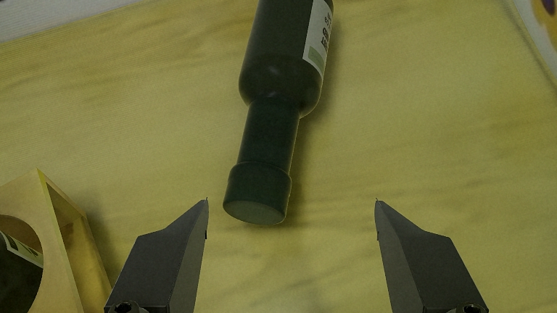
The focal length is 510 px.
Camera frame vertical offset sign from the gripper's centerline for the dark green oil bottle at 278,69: up
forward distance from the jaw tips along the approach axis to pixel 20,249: 6.0 cm
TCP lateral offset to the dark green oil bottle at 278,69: 0.4 cm left
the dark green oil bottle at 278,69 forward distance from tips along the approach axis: 12.4 cm
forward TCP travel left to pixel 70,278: 4.7 cm
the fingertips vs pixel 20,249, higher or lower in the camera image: higher
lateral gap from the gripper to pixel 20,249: 12.1 cm left
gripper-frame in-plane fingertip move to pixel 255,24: 1.6 cm left and 3.3 cm up
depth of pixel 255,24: 29.4 cm
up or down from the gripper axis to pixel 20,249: down
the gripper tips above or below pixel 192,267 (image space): above
